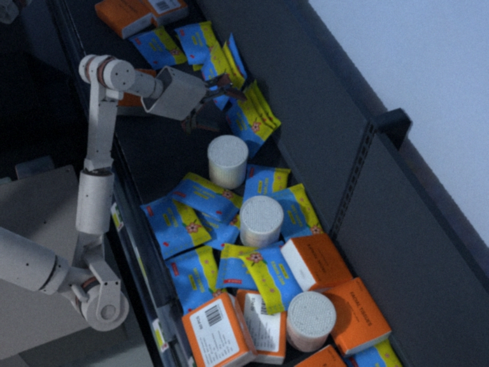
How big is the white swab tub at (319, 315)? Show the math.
Real size ≈ 7.8 cm
Edge pixels: (294, 297), (329, 332)
Size in pixels = √((329 - 294)² + (332 - 297)²) = 49 px
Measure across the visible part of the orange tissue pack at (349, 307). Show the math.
Real size ≈ 11.1 cm
Edge pixels: (339, 285), (368, 347)
Size in pixels = √((368 - 339)² + (347 - 285)²) = 68 px
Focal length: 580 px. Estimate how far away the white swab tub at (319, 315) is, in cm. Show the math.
Distance from the camera = focal length × real size / size in pixels = 580 × 7.8 / 49 = 92.3 cm
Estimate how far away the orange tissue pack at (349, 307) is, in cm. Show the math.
Distance from the camera = focal length × real size / size in pixels = 580 × 11.1 / 68 = 94.7 cm
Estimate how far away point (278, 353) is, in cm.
92.4
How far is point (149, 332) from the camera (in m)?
1.839
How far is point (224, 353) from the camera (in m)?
0.891
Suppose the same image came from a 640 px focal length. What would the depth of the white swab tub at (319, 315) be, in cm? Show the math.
Distance from the camera = focal length × real size / size in pixels = 640 × 7.8 / 49 = 101.9 cm
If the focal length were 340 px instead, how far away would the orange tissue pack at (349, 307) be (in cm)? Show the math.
Distance from the camera = focal length × real size / size in pixels = 340 × 11.1 / 68 = 55.5 cm
